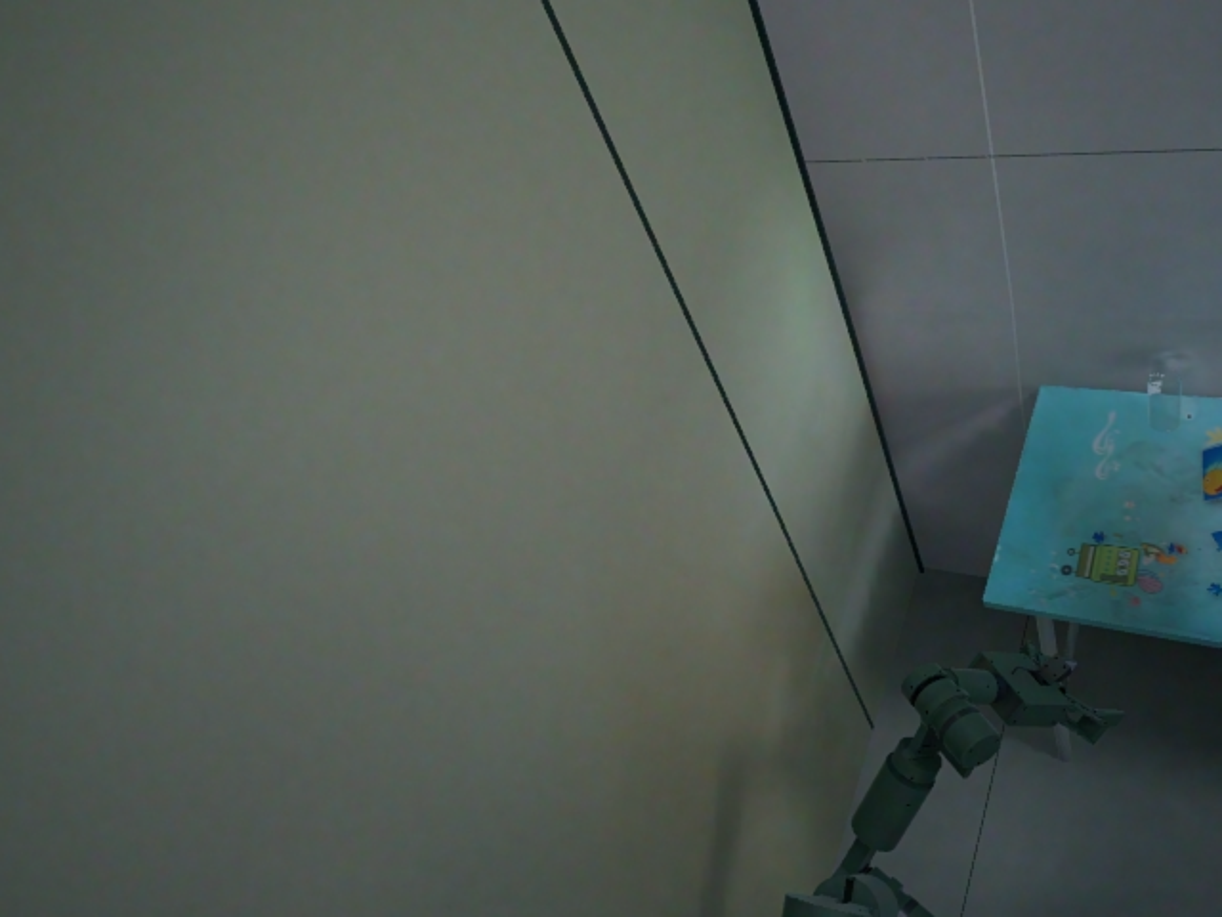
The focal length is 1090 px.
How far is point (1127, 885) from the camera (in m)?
2.106
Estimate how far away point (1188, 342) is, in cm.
175.7
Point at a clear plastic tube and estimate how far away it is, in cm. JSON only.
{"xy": [1163, 383], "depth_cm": 179.3}
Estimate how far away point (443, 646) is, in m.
1.111
